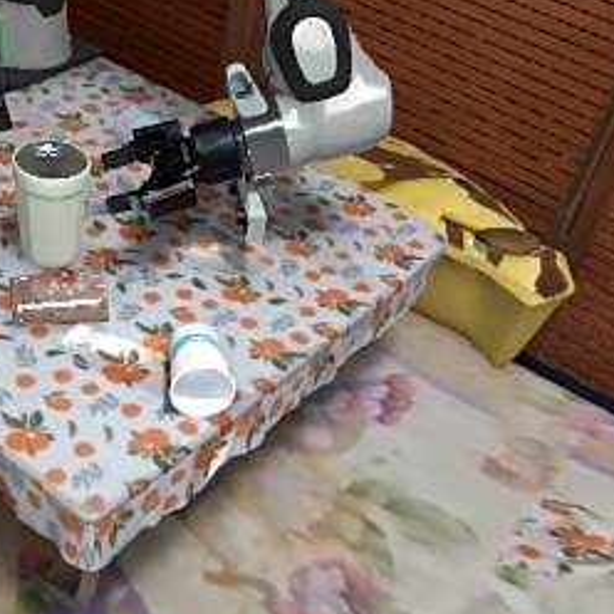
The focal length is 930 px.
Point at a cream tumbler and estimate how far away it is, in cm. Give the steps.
Location: (45, 186)
Endpoints: (51, 141), (51, 269)
Size in pixels = 269 - 141 = 128 px
Actual size ≈ 15.0 cm
Distance from the camera = focal length × actual size / size in pixels = 930 × 15.0 / 128 = 109.0 cm
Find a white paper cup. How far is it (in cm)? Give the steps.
Location: (191, 397)
Endpoints: (201, 324), (201, 415)
Size in pixels = 415 - 324 = 91 px
Actual size ≈ 9.9 cm
Distance from the camera = focal length × actual size / size in pixels = 930 × 9.9 / 91 = 101.2 cm
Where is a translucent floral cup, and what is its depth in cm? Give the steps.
Location: (63, 295)
Endpoints: (10, 300), (108, 292)
Size in pixels = √((108 - 10)² + (300 - 292)²) = 98 px
Actual size ≈ 10.7 cm
Distance from the camera = focal length × actual size / size in pixels = 930 × 10.7 / 98 = 101.5 cm
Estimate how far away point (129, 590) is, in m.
1.116
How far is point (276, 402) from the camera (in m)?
1.062
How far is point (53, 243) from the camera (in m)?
1.097
